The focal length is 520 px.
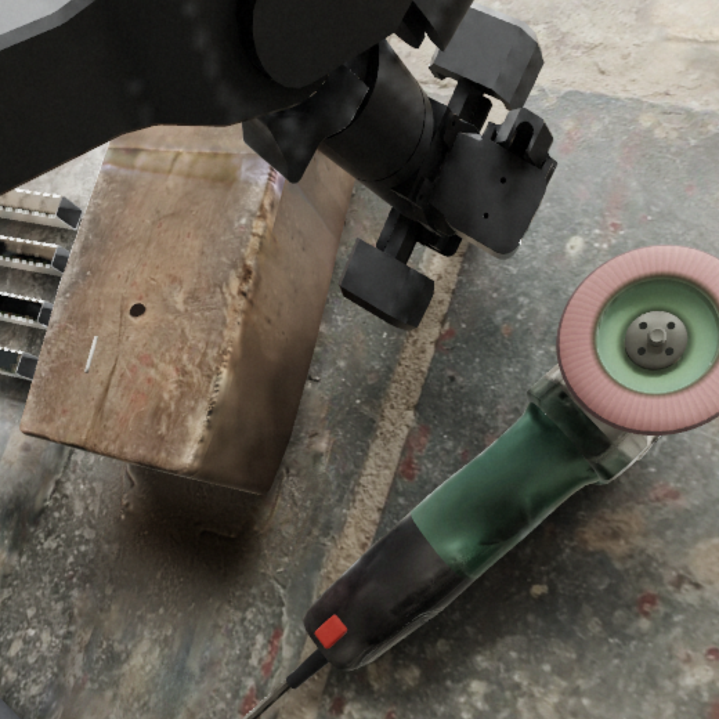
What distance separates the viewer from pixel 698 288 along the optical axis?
259 mm

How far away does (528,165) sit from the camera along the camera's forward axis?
1.021 ft

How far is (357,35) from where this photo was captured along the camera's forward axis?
23.5 centimetres

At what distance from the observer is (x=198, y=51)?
8.40 inches

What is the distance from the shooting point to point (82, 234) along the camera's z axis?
1.462 ft

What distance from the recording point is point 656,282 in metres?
0.273

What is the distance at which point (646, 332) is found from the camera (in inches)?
10.50

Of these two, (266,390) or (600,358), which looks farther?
(266,390)

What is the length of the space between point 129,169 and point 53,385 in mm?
161

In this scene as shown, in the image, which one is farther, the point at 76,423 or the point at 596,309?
the point at 76,423

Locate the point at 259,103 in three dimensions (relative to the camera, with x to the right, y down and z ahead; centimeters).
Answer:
(-3.2, -9.0, 23.5)

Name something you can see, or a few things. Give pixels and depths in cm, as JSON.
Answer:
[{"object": "green angle grinder", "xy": [606, 398], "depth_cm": 25.9}]

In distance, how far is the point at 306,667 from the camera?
1.131 ft

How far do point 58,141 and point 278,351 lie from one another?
21.7cm

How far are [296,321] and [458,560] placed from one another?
22.8 centimetres

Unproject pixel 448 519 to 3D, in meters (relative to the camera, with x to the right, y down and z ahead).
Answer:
(0.054, 0.096, 0.300)

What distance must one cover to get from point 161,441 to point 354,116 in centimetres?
22.1

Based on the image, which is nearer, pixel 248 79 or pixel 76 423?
pixel 248 79
